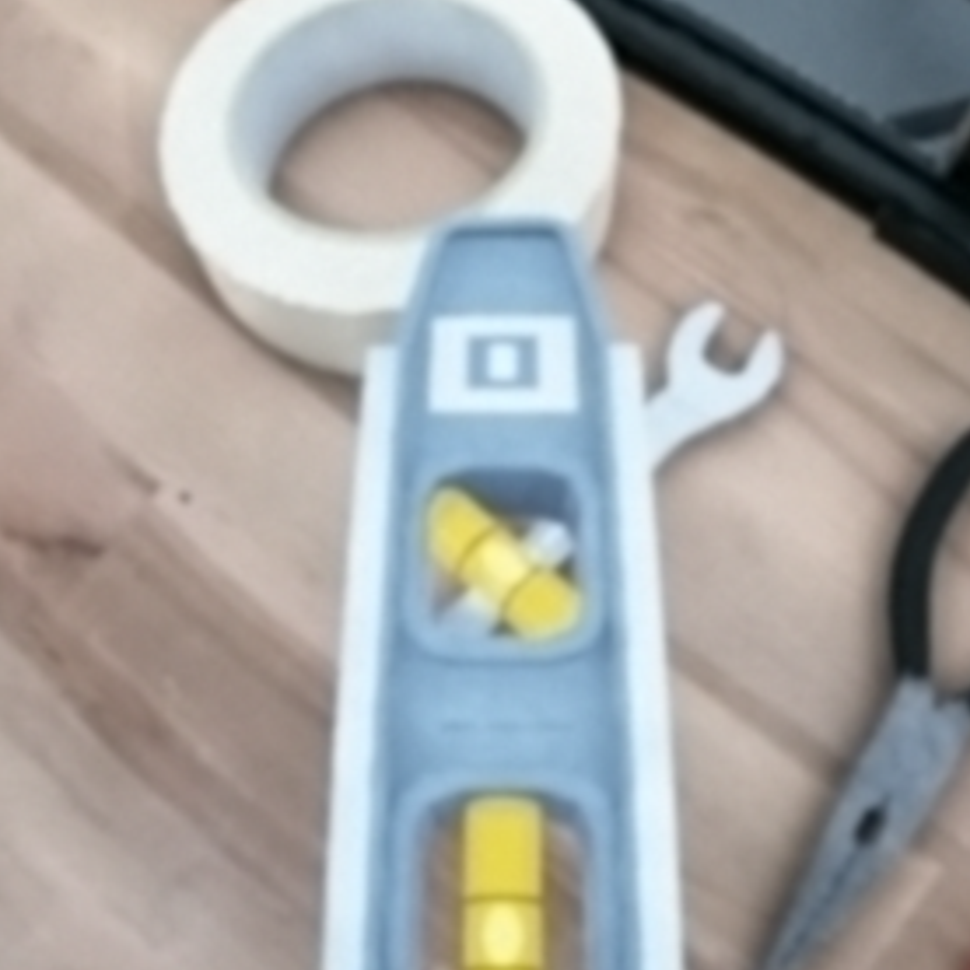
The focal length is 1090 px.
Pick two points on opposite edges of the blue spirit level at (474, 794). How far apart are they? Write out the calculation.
Actual span ≈ 4.2 cm
Edge pixels: (333, 794), (672, 794)
Span in pixels = 672 - 333 = 339 px
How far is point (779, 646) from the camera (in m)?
0.250
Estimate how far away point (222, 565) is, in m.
0.262
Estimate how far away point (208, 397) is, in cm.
27.8
